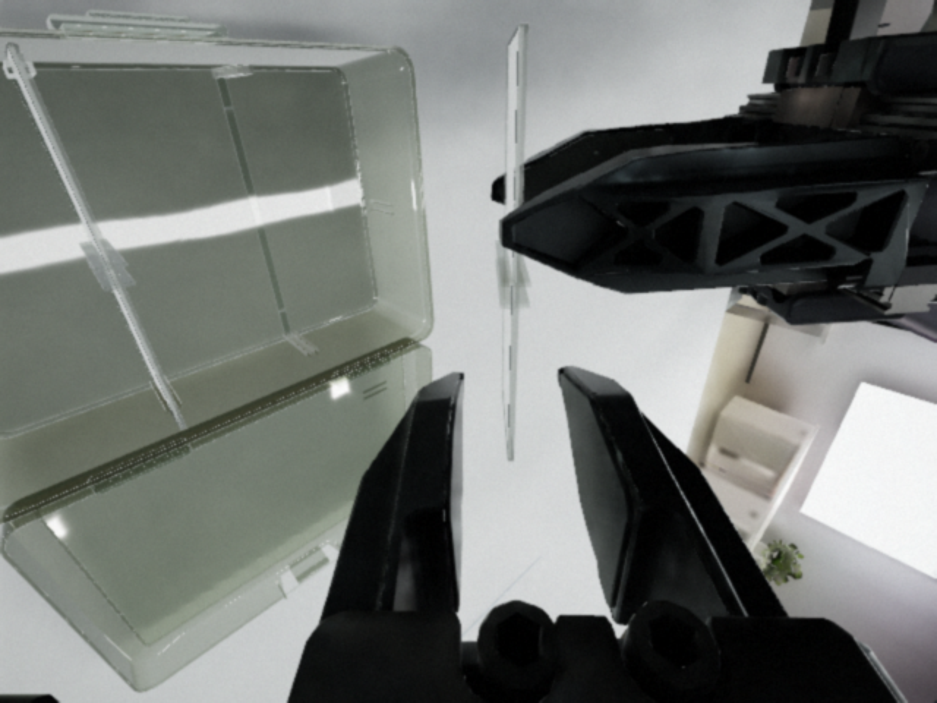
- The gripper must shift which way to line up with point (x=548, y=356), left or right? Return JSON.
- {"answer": "right"}
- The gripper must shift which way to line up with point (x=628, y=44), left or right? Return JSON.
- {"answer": "right"}
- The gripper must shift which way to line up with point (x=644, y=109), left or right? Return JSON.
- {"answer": "right"}
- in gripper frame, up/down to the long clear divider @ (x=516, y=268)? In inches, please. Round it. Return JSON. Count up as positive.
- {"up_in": 1}
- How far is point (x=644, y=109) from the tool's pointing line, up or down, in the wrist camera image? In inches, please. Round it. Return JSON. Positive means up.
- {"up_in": 2}
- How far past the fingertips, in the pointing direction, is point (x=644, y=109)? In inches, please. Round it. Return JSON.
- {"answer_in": 12}
